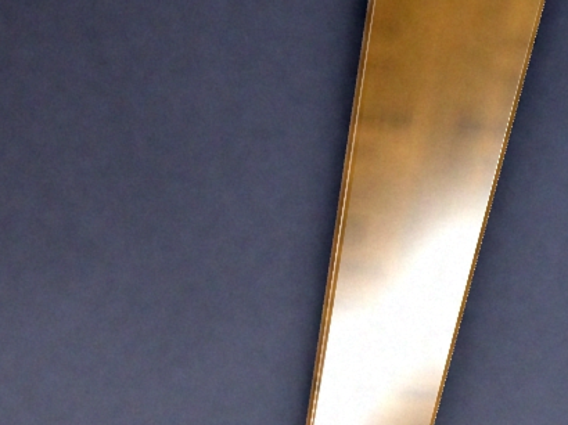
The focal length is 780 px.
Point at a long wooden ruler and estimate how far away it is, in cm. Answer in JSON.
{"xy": [430, 111], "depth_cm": 11.0}
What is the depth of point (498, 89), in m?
0.108
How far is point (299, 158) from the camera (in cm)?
11.9
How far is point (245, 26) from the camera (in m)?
0.108
